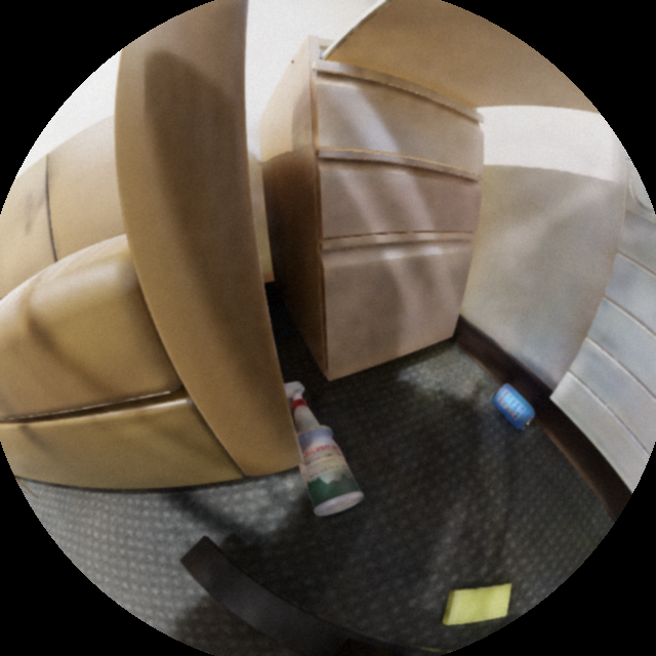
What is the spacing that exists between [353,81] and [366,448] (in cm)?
66.4

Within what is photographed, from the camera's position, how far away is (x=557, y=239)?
31.8cm

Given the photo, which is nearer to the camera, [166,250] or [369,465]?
[166,250]

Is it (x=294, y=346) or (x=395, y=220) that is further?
(x=294, y=346)

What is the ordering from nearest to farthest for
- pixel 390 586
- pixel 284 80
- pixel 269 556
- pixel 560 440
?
pixel 390 586 < pixel 269 556 < pixel 284 80 < pixel 560 440

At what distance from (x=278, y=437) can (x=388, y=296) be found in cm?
31.8

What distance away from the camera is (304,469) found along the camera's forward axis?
1.172ft

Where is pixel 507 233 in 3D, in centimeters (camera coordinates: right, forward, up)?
(44.7, 44.3, 23.5)

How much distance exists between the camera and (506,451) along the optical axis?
388 millimetres

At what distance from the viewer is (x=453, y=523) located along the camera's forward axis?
0.29 metres

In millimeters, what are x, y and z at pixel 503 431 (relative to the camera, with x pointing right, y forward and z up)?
(428, 435, -251)

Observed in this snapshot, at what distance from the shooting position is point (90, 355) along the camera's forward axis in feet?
0.49

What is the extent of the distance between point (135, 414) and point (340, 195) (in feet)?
1.30

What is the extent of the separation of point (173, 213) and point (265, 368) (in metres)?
0.16

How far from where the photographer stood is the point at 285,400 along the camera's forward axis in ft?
0.86

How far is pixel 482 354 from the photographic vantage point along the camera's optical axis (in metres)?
0.62

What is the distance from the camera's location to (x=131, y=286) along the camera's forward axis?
14.9cm
